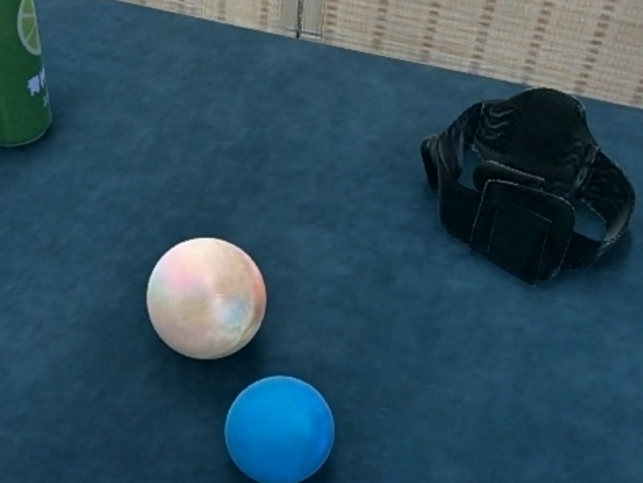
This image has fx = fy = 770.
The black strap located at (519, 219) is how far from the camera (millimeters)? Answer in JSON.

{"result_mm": 473}

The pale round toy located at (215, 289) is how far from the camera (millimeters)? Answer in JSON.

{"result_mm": 374}

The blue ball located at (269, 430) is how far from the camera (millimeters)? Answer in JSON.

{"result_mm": 335}

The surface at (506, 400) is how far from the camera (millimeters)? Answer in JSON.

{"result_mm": 415}

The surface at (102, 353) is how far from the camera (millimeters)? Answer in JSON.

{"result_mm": 410}

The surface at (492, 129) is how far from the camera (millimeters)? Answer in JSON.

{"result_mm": 558}

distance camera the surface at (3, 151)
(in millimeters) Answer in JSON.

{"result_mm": 538}

